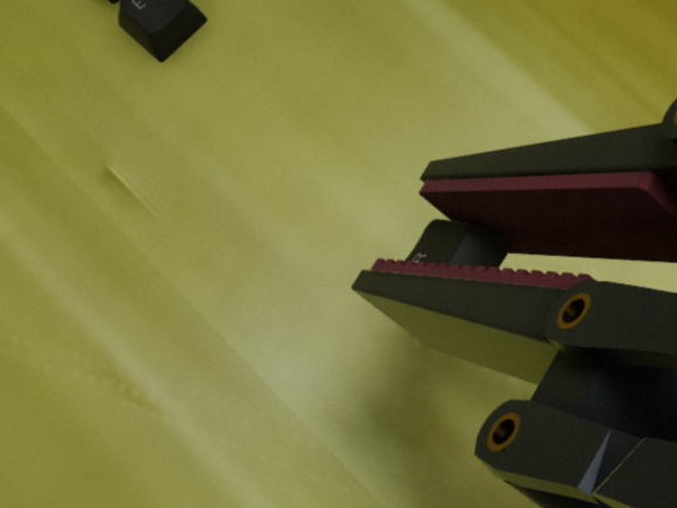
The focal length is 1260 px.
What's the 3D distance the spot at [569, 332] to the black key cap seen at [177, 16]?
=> about 19.3 cm
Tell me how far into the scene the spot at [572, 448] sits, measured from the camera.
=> about 15.6 cm
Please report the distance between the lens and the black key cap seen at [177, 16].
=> about 33.3 cm
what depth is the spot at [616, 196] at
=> about 19.9 cm
